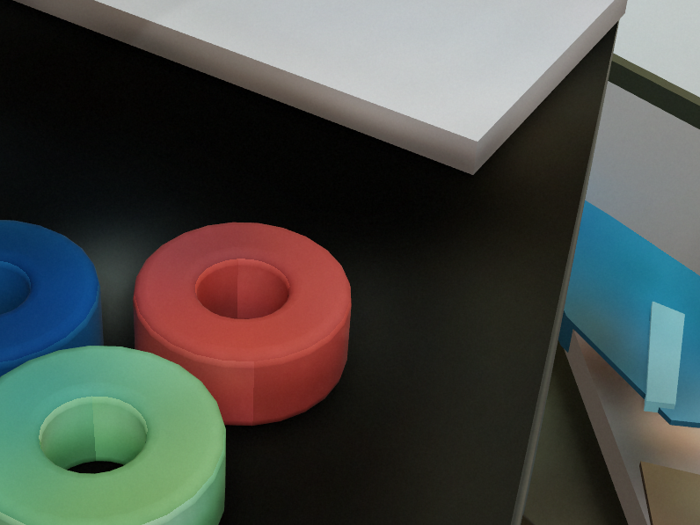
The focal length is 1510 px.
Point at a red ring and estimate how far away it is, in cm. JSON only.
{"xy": [290, 303], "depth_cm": 23.7}
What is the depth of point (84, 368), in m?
0.22
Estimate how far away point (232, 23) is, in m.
0.32
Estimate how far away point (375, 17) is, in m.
0.32
